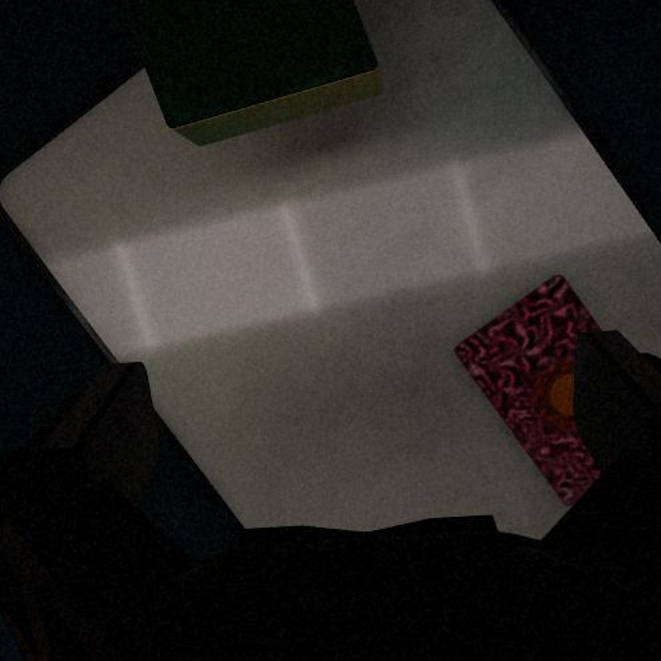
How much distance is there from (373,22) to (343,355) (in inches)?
5.61

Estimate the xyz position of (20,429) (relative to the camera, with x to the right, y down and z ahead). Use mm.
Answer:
(-143, 46, 343)

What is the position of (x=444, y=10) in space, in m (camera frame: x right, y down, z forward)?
(0.048, -0.135, 0.312)

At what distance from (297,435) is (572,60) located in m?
0.201

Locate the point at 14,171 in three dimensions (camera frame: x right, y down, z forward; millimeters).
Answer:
(-138, -70, 326)

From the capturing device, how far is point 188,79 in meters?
0.220

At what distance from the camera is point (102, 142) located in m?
0.323

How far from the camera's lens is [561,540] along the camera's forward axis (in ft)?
0.243

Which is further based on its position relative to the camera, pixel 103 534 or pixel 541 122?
pixel 541 122

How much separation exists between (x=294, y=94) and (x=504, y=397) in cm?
16.7

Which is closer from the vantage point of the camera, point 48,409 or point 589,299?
point 589,299

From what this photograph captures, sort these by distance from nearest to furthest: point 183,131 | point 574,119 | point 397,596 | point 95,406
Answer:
point 397,596
point 95,406
point 183,131
point 574,119

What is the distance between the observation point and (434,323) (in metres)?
0.324

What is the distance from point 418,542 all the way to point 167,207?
264 mm

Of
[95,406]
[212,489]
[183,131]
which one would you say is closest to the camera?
[95,406]

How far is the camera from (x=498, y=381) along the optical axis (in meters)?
0.323

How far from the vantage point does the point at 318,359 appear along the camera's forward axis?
0.328 metres

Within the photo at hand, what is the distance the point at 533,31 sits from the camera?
318 mm

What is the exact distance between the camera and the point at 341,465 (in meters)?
0.332

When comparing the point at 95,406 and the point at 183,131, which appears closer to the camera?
the point at 95,406

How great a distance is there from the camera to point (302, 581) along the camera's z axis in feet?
0.264

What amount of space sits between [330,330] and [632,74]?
0.556 ft

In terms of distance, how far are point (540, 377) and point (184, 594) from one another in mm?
271
